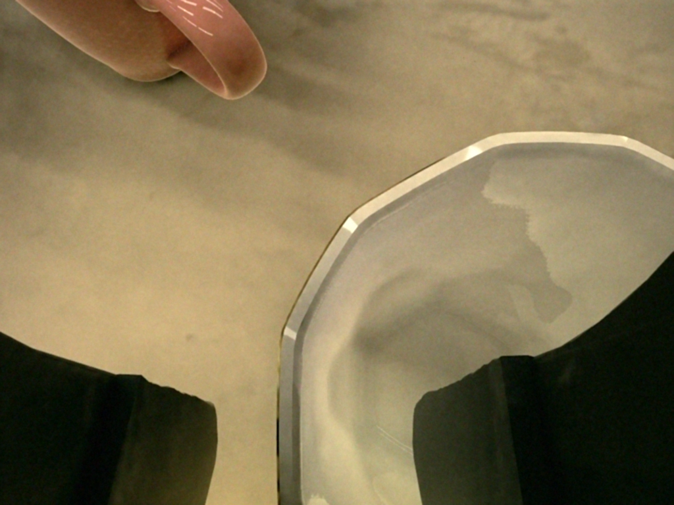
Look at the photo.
The camera is separated from the point at (x=335, y=204) by 201 mm.
Between the point at (x=626, y=185) and the point at (x=199, y=260), the one that comes first in depth is the point at (x=626, y=185).
For the point at (x=460, y=214) versus the point at (x=626, y=110), closer to the camera is the point at (x=460, y=214).
